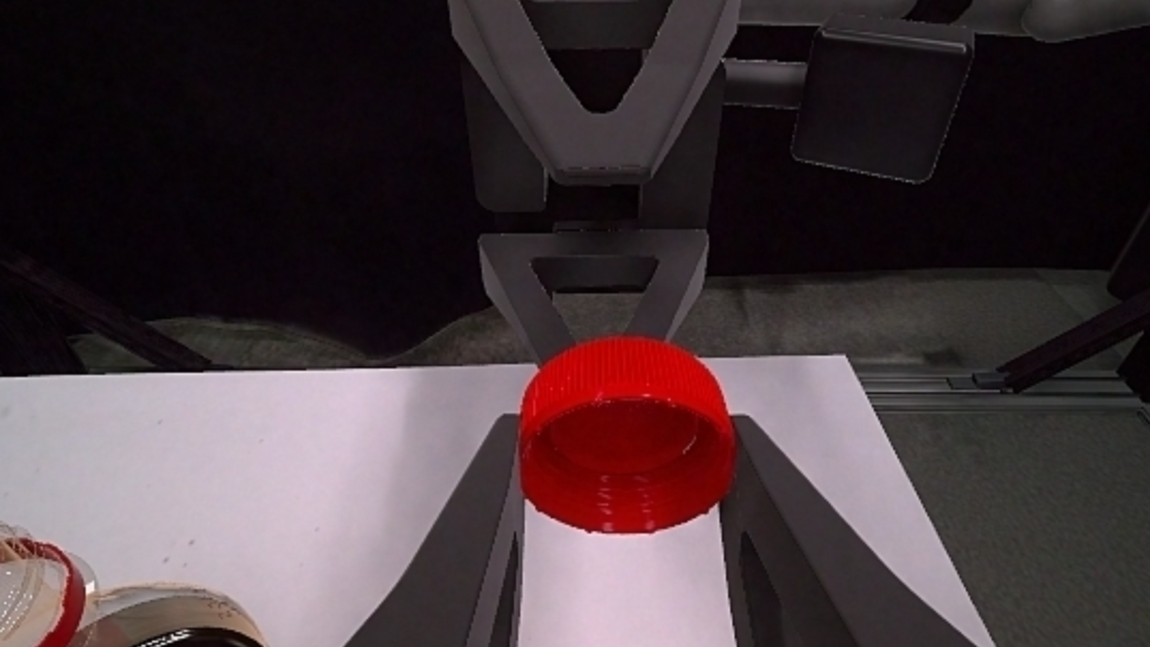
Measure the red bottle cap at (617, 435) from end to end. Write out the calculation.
Actual size ≈ 2.7 cm
Opposite edges: (520, 435), (734, 435)
Size in pixels = 734 − 520 = 214 px
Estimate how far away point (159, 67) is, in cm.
100.7
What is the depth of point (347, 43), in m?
0.91
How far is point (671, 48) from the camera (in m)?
0.12
